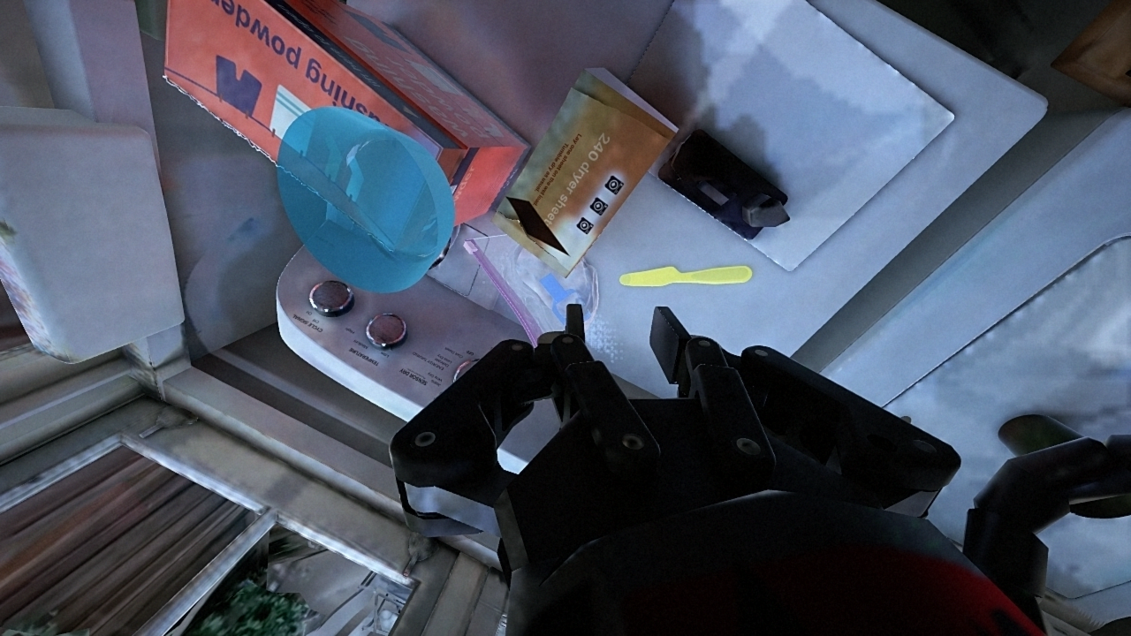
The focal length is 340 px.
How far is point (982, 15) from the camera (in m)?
0.911
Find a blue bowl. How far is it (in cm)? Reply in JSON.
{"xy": [388, 189], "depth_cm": 27.1}
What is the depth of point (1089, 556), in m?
0.527
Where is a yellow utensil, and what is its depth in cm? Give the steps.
Location: (641, 278)
Edges: (620, 277), (751, 273)
Span in pixels = sqrt((751 - 620)**2 + (277 - 273)**2) = 131 px
True span ~ 17.0 cm
Distance from the camera = focal length * true span / span in pixels = 340 * 17.0 / 131 = 44.1 cm
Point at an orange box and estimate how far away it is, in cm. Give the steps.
Location: (585, 130)
Edges: (521, 245), (635, 93)
Span in pixels = sqrt((635 - 521)**2 + (245 - 93)**2) = 190 px
True span ~ 17.5 cm
Distance from the camera = focal length * true span / span in pixels = 340 * 17.5 / 190 = 31.3 cm
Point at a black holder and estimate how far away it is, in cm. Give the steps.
Location: (744, 208)
Edges: (676, 150), (775, 227)
Span in pixels = sqrt((775 - 676)**2 + (227 - 150)**2) = 125 px
True span ~ 13.5 cm
Distance from the camera = focal length * true span / span in pixels = 340 * 13.5 / 125 = 36.7 cm
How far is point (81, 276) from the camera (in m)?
0.389
